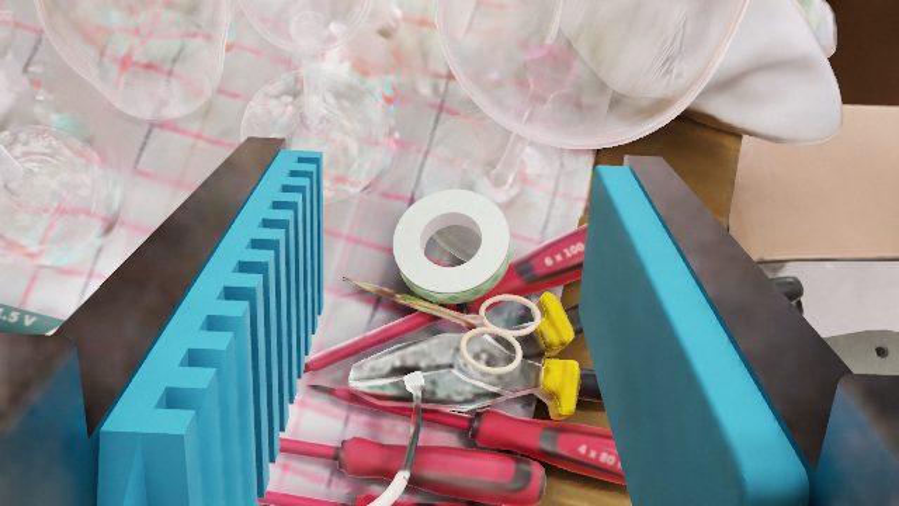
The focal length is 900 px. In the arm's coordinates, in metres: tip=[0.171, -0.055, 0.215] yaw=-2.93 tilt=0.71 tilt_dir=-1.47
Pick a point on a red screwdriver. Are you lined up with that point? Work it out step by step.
Red screwdriver: pixel (467, 468)
Where the gripper would land if lowered straight down: (366, 461)
Gap right in the picture ~ 0.040 m
Gap up in the picture ~ -0.001 m
Picture right, in the arm's axes = (cos(yaw), sin(yaw)) = (cos(-2.93), sin(-2.93)) = (-0.978, -0.210)
Picture up, in the arm's axes = (-sin(yaw), cos(yaw)) = (0.210, -0.978)
Move = gap right * picture right + gap up * picture up = 0.040 * (-0.978, -0.210) + (-0.001) * (0.210, -0.978) = (-0.039, -0.007) m
New position = tip + move = (0.171, -0.055) + (-0.039, -0.007) = (0.132, -0.062) m
Length of the move = sqrt((-0.039)**2 + (-0.007)**2) = 0.040 m
Lined up (within 0.02 m)? 0.040 >= 0.02, so no
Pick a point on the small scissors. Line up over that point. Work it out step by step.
Small scissors: pixel (409, 301)
Where the gripper would land if lowered straight down: (366, 461)
Gap right in the picture ~ 0.014 m
Gap up in the picture ~ 0.068 m
Picture right, in the arm's axes = (cos(yaw), sin(yaw)) = (cos(-2.93), sin(-2.93)) = (-0.978, -0.210)
Picture up, in the arm's axes = (-sin(yaw), cos(yaw)) = (0.210, -0.978)
Move = gap right * picture right + gap up * picture up = 0.014 * (-0.978, -0.210) + 0.068 * (0.210, -0.978) = (0.001, -0.069) m
New position = tip + move = (0.171, -0.055) + (0.001, -0.069) = (0.172, -0.124) m
Length of the move = sqrt(0.001**2 + (-0.069)**2) = 0.069 m
Lined up before the move (within 0.02 m)? 0.069 >= 0.02, so no
